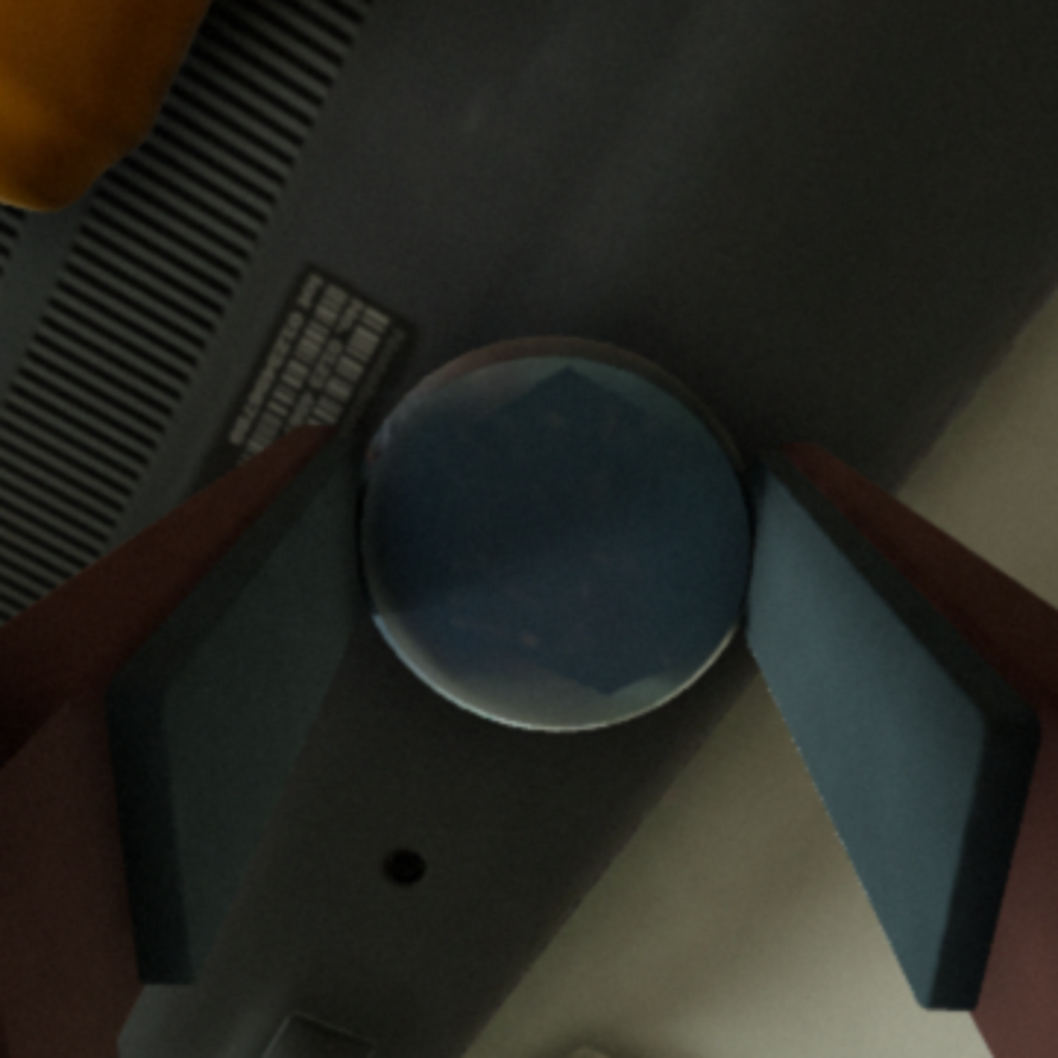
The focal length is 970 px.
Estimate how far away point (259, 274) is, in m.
0.117
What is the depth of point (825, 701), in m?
0.076
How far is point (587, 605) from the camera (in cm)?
10.3
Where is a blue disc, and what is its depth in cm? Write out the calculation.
Location: (517, 593)
Endpoints: (354, 533), (756, 533)
Span in the image = 756 - 354 = 402 px
Real span ~ 4.2 cm
Distance from the camera = focal length * real span / span in the image = 970 * 4.2 / 402 = 10.1 cm
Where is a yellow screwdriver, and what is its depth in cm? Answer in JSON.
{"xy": [19, 16], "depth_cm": 8.4}
